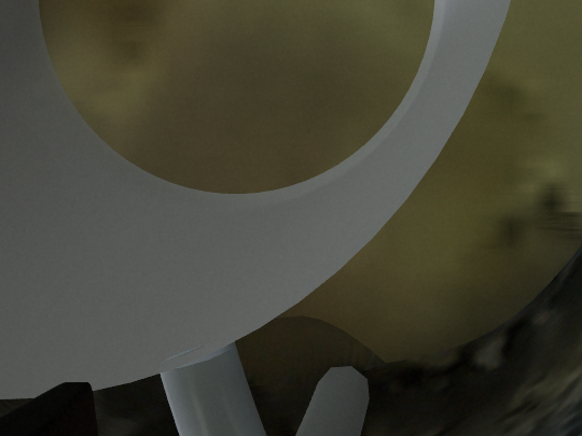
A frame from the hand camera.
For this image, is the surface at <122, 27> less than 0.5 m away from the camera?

yes

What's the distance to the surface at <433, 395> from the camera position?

That's 0.32 m.

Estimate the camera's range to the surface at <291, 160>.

0.33 m from the camera.

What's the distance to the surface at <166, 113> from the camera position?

It's about 0.34 m away.

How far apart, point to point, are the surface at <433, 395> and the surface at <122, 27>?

Straight line: 0.13 m.

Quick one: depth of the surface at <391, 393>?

It's roughly 0.33 m from the lens.

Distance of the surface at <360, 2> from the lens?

It's about 0.33 m away.

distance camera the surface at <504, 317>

About 0.33 m.

